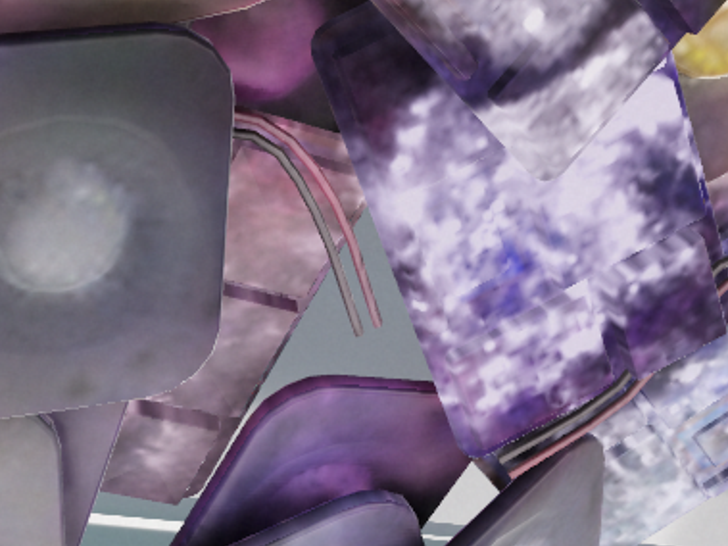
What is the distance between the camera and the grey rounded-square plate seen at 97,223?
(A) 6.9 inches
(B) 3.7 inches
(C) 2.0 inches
A
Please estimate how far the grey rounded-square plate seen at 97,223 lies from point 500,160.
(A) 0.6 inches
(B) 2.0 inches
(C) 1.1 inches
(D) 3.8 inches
B
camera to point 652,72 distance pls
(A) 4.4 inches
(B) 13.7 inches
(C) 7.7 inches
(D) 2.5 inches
C
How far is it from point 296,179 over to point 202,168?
0.7 inches
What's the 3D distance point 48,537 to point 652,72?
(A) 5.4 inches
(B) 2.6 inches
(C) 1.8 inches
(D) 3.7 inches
D
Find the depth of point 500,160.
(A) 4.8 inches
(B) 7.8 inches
B
